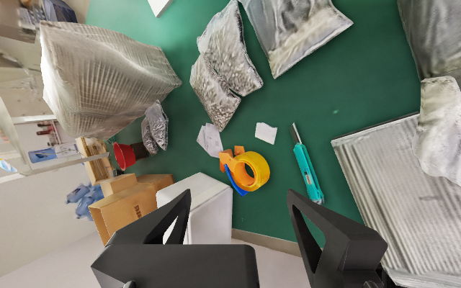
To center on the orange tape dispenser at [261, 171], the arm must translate right.
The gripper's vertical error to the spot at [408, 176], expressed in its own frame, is 6cm down.
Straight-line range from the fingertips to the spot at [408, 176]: 31cm.
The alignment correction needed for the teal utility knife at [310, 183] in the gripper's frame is 18cm right and 14cm down.
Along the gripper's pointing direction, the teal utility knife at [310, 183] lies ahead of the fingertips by 20cm.
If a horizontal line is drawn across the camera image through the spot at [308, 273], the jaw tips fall above it.
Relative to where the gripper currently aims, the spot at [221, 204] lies 4cm left and 30cm down.
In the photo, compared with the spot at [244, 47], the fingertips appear lower.
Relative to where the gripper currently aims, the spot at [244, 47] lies 3cm right and 15cm up.
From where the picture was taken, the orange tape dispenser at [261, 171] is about 46cm away.
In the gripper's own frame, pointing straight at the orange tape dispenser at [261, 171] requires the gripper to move down.
